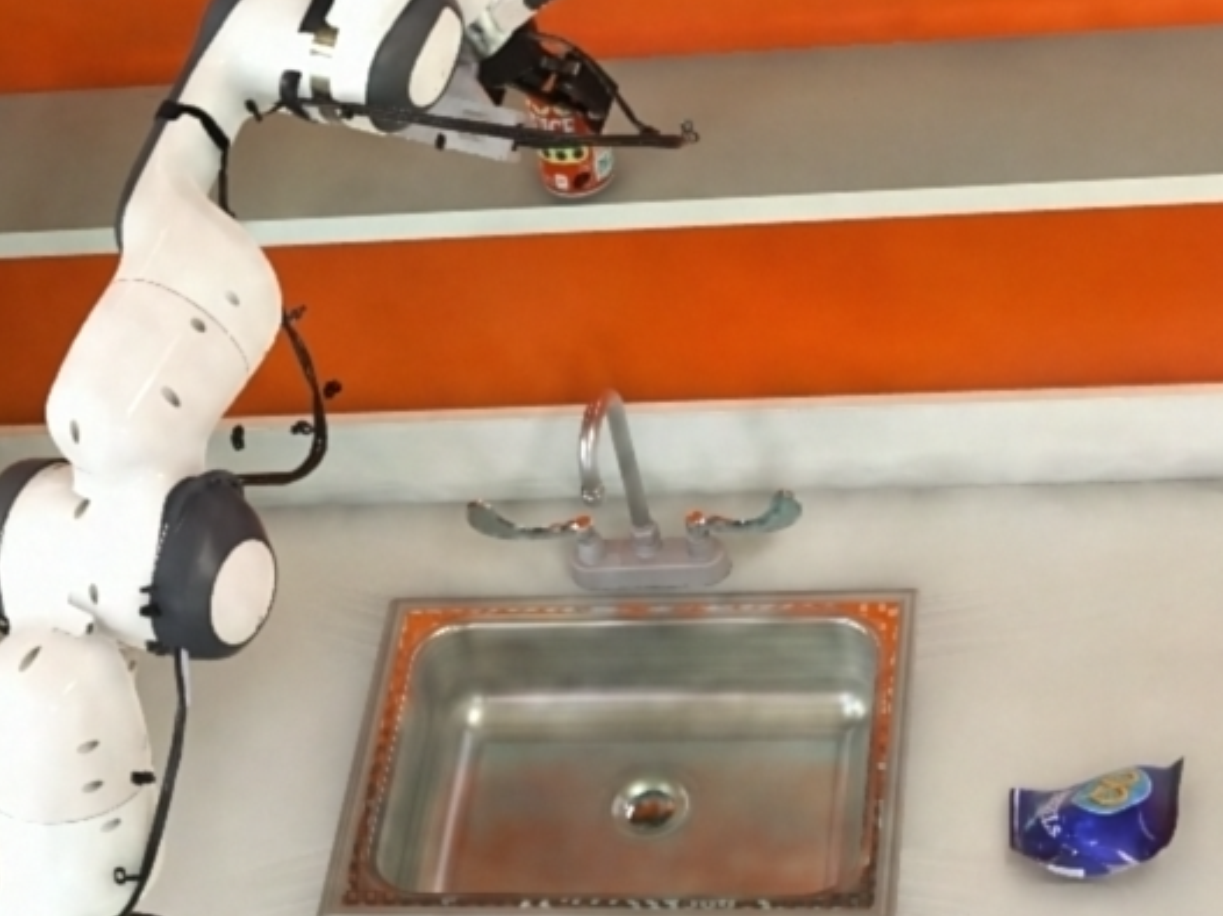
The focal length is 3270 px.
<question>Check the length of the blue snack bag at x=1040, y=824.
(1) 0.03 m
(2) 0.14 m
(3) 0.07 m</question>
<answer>(2) 0.14 m</answer>
